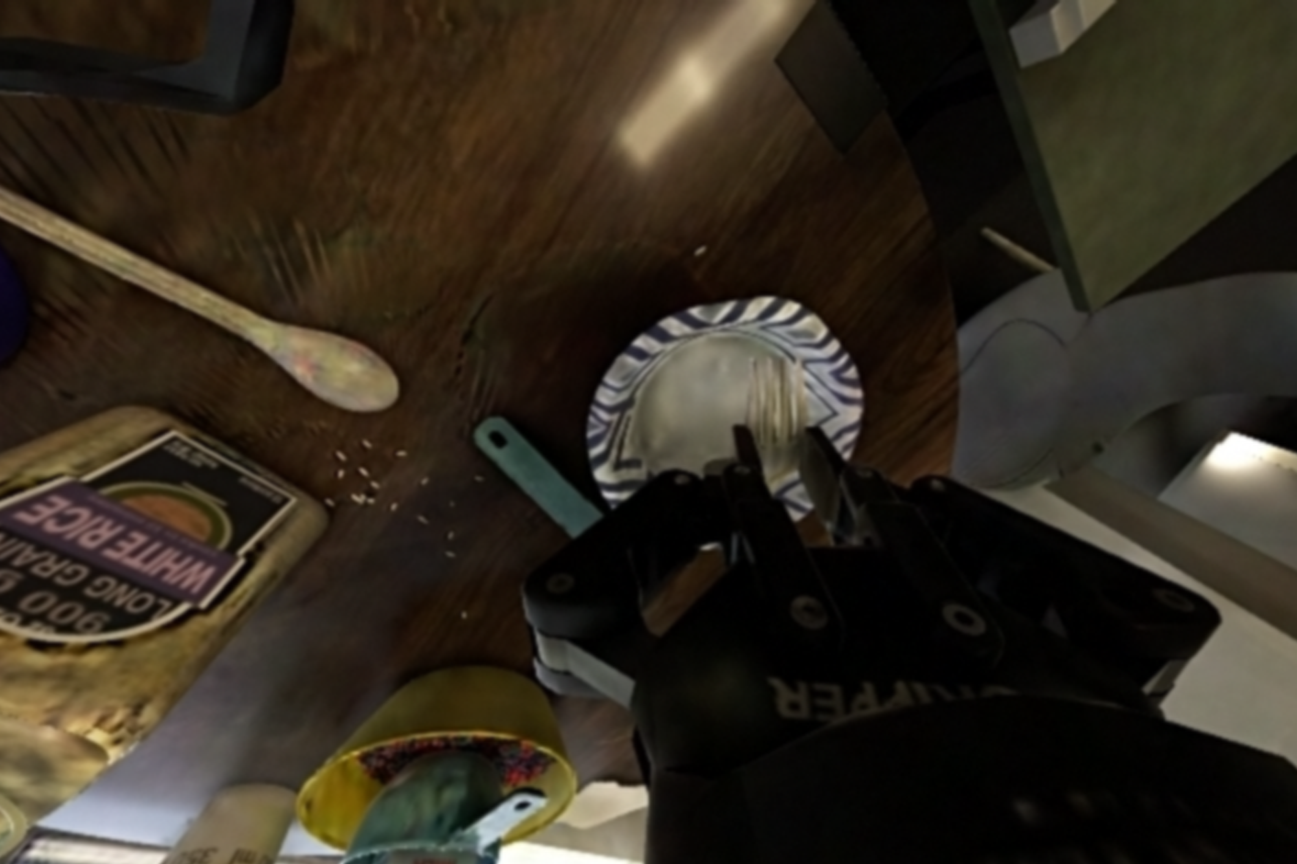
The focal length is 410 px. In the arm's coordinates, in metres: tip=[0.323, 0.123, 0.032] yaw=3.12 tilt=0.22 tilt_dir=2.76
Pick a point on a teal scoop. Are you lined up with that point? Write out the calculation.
Teal scoop: at (579, 513)
Spot straight below the gripper: (722, 379)
Gap right in the picture ≈ -0.090 m
Gap up in the picture ≈ -0.068 m
Picture right, in the arm's axes = (cos(yaw), sin(yaw)) = (cos(3.12), sin(3.12)) = (-1.000, 0.022)
Picture up, in the arm's axes = (-sin(yaw), cos(yaw)) = (-0.022, -1.000)
Move = gap right · picture right + gap up · picture up = -0.090 · (-1.000, 0.022) + (-0.068) · (-0.022, -1.000) = (0.091, 0.066) m
Goal = tip + move = (0.323, 0.123) + (0.091, 0.066) = (0.414, 0.189) m
Distance to move = √(0.091² + 0.066²) = 0.112 m
Lined up (within 0.02 m)? 0.112 ≥ 0.02, so no
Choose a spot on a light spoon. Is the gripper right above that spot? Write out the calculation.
Light spoon: at (372, 390)
Spot straight below the gripper: (722, 379)
Gap right in the picture ≈ -0.180 m
Gap up in the picture ≈ 0.008 m (measured in the arm's xy plane; from this camera angle, the point appears below the landing spot)
Picture right, in the arm's axes = (cos(yaw), sin(yaw)) = (cos(3.12), sin(3.12)) = (-1.000, 0.022)
Picture up, in the arm's axes = (-sin(yaw), cos(yaw)) = (-0.022, -1.000)
Move = gap right · picture right + gap up · picture up = -0.180 · (-1.000, 0.022) + 0.008 · (-0.022, -1.000) = (0.180, -0.012) m
Goal = tip + move = (0.323, 0.123) + (0.180, -0.012) = (0.503, 0.111) m
Distance to move = √(0.180² + (-0.012)²) = 0.180 m
Lined up (within 0.02 m)? 0.180 ≥ 0.02, so no
